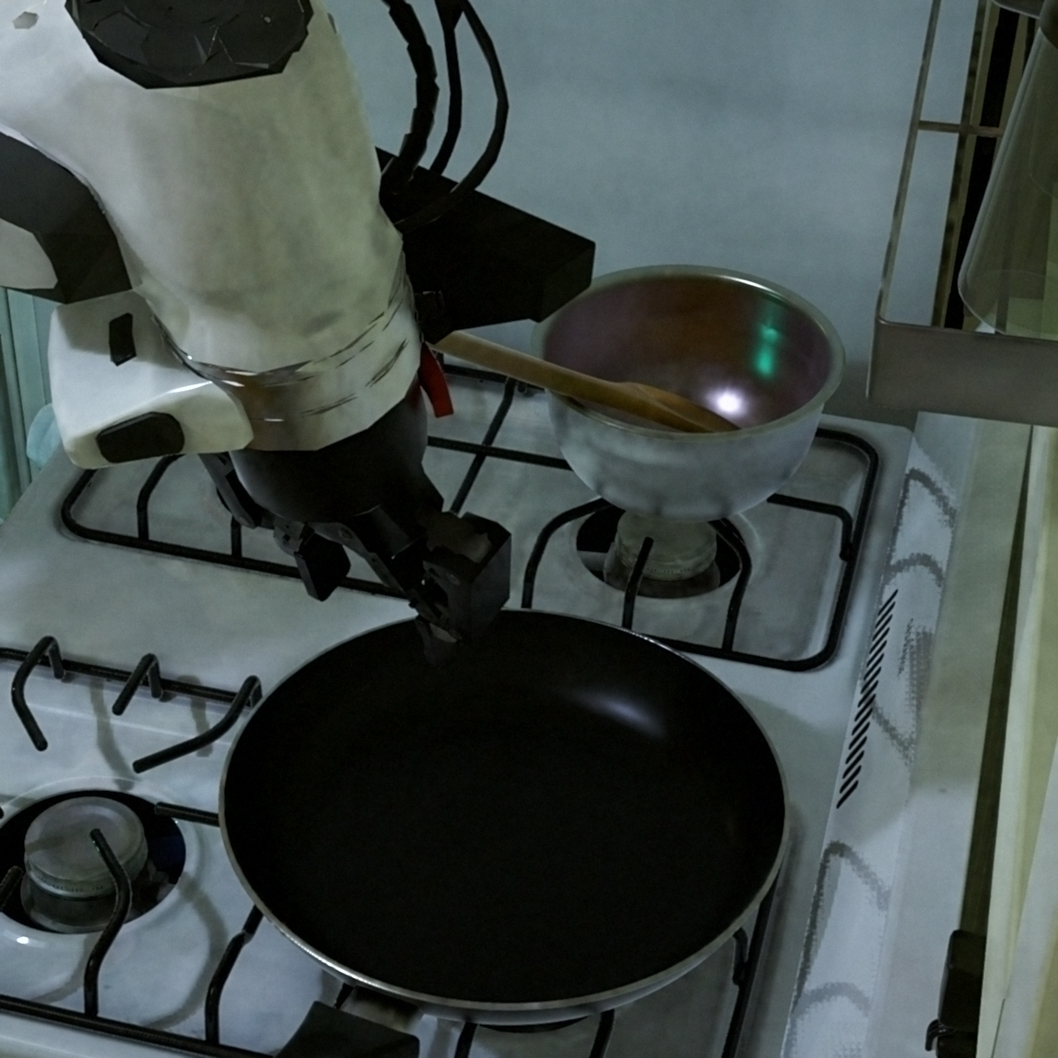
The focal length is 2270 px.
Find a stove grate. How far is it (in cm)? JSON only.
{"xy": [122, 1029], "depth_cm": 102.9}
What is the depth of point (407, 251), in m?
0.833
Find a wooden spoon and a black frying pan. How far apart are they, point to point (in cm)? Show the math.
Wooden spoon: at (480, 355), depth ≈ 115.8 cm
Black frying pan: at (427, 788), depth ≈ 111.6 cm
Difference in the image plane ≈ 21.8 cm
Depth difference = 115.8 - 111.6 = 4.2 cm
Total distance = √(difference in the image plane² + depth difference²) = √(21.8² + 4.2²) = 22.2 cm
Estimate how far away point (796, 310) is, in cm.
131.4
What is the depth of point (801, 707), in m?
1.215
